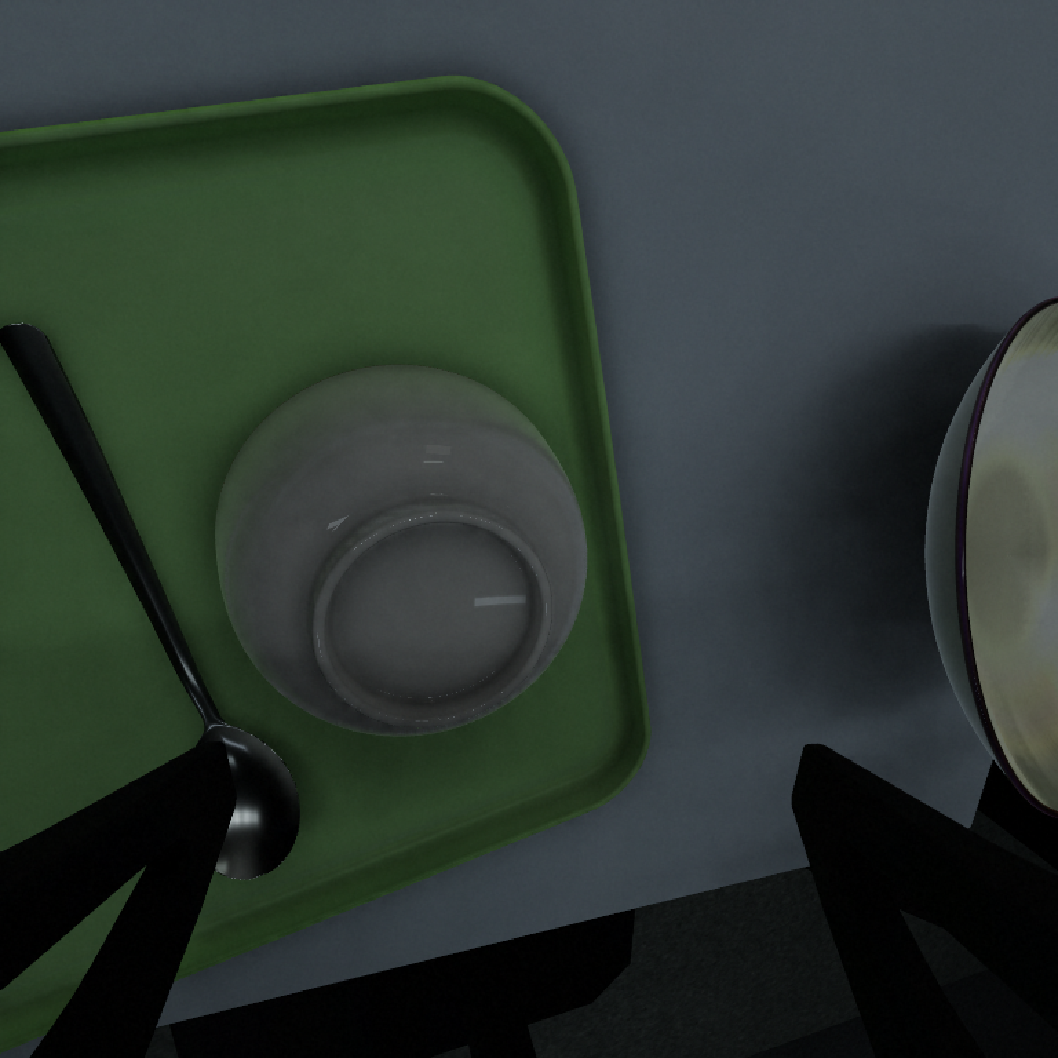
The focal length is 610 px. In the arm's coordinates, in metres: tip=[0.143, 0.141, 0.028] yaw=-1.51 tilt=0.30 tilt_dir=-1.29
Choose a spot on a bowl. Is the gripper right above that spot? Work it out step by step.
Bowl: pixel (415, 517)
Spot straight below the gripper: (455, 624)
Gap right in the image ≈ -0.009 m
Gap up in the image ≈ 0.032 m
Image right, in the arm's axes = (cos(yaw), sin(yaw)) = (cos(-1.51), sin(-1.51)) = (0.061, -0.998)
Image up, in the arm's axes = (-sin(yaw), cos(yaw)) = (0.998, 0.061)
Move = gap right × image right + gap up × image up = -0.009 × (0.061, -0.998) + 0.032 × (0.998, 0.061) = (0.031, 0.011) m
Target = tip + move = (0.143, 0.141) + (0.031, 0.011) = (0.174, 0.152) m
Distance to move = √(0.031² + 0.011²) = 0.033 m
Lined up (within 0.02 m)? 0.033 ≥ 0.02, so no
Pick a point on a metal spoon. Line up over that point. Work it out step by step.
Metal spoon: pixel (267, 810)
Spot straight below the gripper: (455, 624)
Gap right in the image ≈ -0.060 m
Gap up in the image ≈ -0.092 m
Image right, in the arm's axes = (cos(yaw), sin(yaw)) = (cos(-1.51), sin(-1.51)) = (0.061, -0.998)
Image up, in the arm's axes = (-sin(yaw), cos(yaw)) = (0.998, 0.061)
Move = gap right × image right + gap up × image up = -0.060 × (0.061, -0.998) + (-0.092) × (0.998, 0.061) = (-0.095, 0.054) m
Target = tip + move = (0.143, 0.141) + (-0.095, 0.054) = (0.048, 0.195) m
Distance to move = √((-0.095)² + 0.054²) = 0.109 m
Lined up to begin with (within 0.02 m)? 0.109 ≥ 0.02, so no
